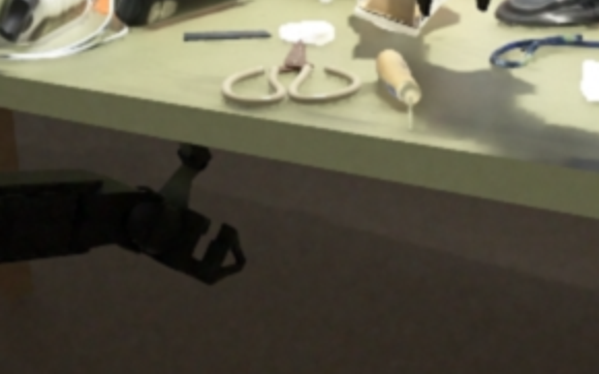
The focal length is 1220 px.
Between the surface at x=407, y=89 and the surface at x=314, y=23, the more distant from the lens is the surface at x=314, y=23.
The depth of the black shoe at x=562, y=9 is 114.1 centimeters.
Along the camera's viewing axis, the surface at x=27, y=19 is 115.3 centimeters out.
